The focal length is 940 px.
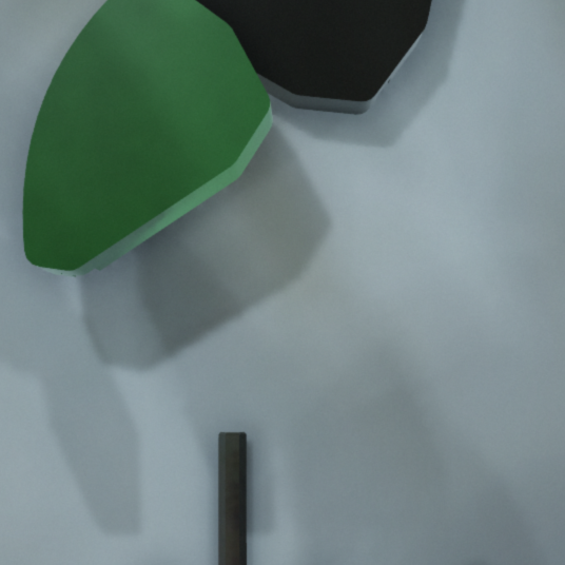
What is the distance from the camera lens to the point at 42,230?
15.8 centimetres

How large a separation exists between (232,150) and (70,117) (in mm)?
29

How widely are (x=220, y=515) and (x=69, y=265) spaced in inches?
2.16

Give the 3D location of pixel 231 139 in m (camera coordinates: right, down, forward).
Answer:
(-0.009, -0.024, 0.159)

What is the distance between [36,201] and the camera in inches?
6.24

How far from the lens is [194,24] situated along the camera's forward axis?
16.1 centimetres

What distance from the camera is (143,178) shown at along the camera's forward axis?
15.8 cm

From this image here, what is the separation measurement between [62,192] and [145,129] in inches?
0.70

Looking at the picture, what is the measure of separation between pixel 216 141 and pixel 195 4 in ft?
0.080

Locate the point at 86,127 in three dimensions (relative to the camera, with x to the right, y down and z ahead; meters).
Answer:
(-0.033, -0.026, 0.160)

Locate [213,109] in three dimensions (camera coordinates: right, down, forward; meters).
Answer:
(-0.012, -0.029, 0.159)

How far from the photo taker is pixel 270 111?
0.161 m

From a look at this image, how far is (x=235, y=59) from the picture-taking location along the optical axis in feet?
0.526

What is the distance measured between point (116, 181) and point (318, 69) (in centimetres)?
4.5

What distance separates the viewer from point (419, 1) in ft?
0.581

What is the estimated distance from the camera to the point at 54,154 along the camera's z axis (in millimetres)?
159

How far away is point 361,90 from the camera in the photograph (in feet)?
0.577
